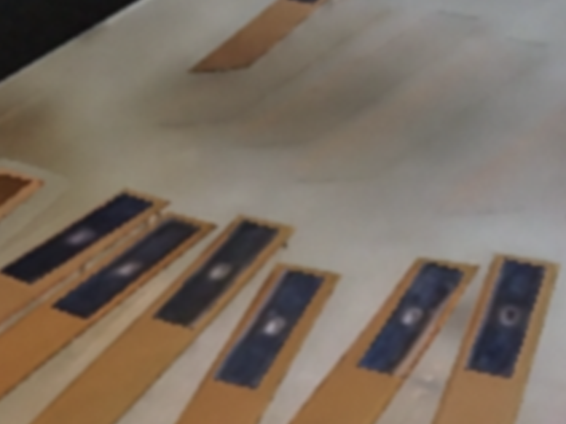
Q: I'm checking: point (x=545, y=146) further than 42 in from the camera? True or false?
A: False
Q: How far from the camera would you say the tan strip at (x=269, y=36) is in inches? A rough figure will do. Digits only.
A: 23
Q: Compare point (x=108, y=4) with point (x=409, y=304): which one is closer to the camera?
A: point (x=409, y=304)
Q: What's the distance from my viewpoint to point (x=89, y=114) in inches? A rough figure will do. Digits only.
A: 20
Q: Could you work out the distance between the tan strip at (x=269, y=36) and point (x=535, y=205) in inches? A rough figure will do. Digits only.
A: 5
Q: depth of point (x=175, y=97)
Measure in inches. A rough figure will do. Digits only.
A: 21
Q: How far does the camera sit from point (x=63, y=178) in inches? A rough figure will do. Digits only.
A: 19
